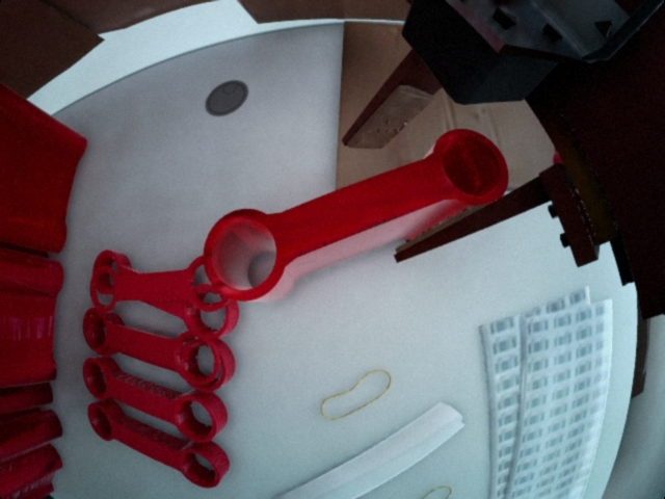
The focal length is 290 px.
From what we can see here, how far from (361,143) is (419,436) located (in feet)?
0.638

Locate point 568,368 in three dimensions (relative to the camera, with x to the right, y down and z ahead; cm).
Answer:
(20.0, 10.1, 16.8)

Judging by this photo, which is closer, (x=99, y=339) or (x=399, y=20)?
(x=99, y=339)

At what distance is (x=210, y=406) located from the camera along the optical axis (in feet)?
0.551

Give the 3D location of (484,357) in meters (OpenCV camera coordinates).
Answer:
(0.112, 0.079, 0.179)

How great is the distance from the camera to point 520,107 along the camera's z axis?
0.205m

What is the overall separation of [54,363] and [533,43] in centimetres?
42.6

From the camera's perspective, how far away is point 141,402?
16.9 centimetres

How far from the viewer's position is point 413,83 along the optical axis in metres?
0.093

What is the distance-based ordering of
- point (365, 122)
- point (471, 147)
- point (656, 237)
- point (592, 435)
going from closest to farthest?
point (656, 237), point (365, 122), point (471, 147), point (592, 435)

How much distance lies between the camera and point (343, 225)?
0.121 m

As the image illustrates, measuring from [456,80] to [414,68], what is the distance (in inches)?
2.15

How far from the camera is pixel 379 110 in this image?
0.336ft

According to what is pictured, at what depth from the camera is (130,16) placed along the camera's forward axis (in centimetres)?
16.5

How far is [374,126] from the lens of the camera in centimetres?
11.1

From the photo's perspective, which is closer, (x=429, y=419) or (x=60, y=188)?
(x=429, y=419)

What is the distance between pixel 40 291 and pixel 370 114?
0.351 meters
